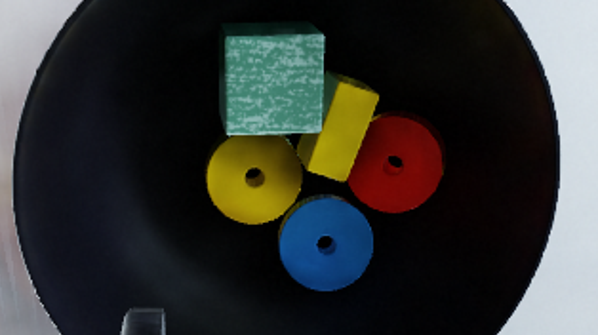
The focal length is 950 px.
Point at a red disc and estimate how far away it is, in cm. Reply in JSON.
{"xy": [418, 132], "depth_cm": 33.2}
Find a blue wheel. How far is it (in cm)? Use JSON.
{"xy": [341, 271], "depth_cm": 35.4}
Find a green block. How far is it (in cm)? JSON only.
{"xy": [292, 73], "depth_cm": 31.0}
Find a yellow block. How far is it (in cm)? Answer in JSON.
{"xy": [334, 149], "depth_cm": 32.6}
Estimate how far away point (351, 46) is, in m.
0.34
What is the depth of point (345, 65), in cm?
34.3
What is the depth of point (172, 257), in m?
0.37
